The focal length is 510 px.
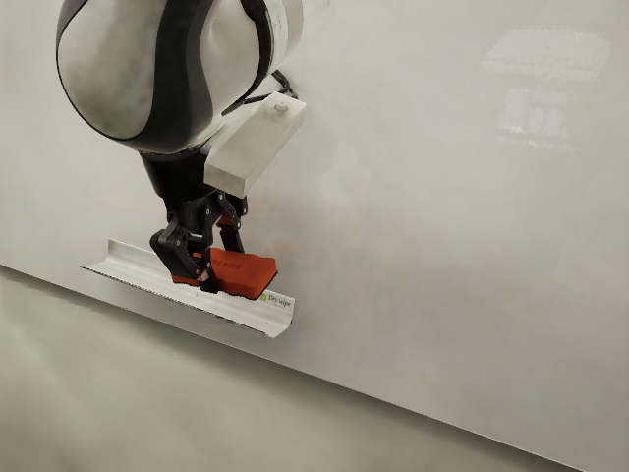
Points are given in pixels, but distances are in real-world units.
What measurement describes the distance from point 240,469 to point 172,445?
126 millimetres

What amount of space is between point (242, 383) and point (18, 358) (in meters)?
0.490

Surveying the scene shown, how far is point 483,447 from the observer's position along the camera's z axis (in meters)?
0.584

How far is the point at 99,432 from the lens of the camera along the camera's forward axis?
0.870m

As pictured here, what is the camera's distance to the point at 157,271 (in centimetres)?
70.5

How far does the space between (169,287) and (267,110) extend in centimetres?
32.4

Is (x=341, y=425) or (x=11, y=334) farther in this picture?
(x=11, y=334)

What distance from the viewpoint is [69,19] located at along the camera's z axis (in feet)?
0.885

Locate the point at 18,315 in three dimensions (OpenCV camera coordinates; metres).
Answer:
(-0.529, 0.141, 0.906)

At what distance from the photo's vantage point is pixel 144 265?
713 mm

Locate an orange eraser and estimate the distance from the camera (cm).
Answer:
(253,276), 54.4 cm

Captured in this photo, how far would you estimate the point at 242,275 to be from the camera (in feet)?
1.795

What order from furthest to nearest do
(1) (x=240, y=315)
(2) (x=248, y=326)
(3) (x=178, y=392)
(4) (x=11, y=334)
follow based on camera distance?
(4) (x=11, y=334) → (3) (x=178, y=392) → (1) (x=240, y=315) → (2) (x=248, y=326)

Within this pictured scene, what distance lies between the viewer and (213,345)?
72.7cm

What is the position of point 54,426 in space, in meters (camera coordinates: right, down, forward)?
(-0.472, 0.345, 0.921)

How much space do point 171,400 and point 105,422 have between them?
164 mm

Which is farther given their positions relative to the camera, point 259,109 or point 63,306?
point 63,306

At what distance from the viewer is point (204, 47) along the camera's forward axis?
0.895 ft
